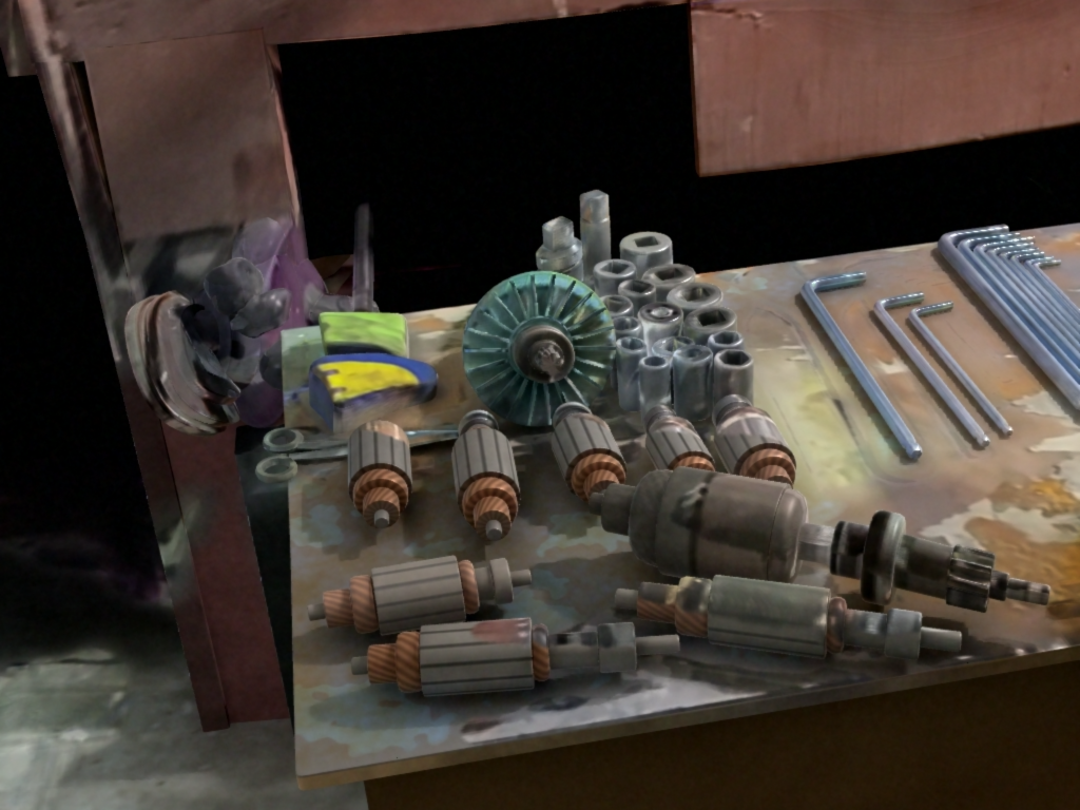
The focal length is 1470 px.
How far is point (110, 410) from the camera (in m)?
1.687
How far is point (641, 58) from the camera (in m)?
1.582
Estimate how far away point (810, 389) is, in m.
0.820
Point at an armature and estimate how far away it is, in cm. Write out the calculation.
Position in the image: (715, 541)
Edge pixels: (588, 506), (1009, 576)
Apparent size = √((1009 − 588)² + (576 − 506)²) = 427 px
Actual size ≈ 18.6 cm
Depth = focal length × actual size ÷ apparent size = 1470 × 18.6 ÷ 427 = 64.0 cm
